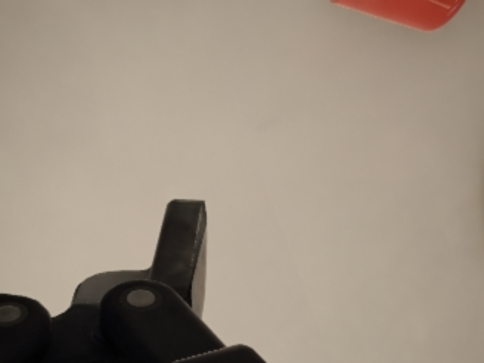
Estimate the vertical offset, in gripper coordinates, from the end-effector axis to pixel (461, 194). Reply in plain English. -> In gripper coordinates, the vertical correction needed to align with pixel (461, 194) is 7.5 centimetres down.
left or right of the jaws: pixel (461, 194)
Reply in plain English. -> With respect to the fingers, pixel (461, 194) is located on the right.
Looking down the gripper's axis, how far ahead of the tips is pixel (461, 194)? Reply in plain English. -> Counting only the direction the gripper points, pixel (461, 194) is ahead of the jaw tips by 20.3 centimetres.
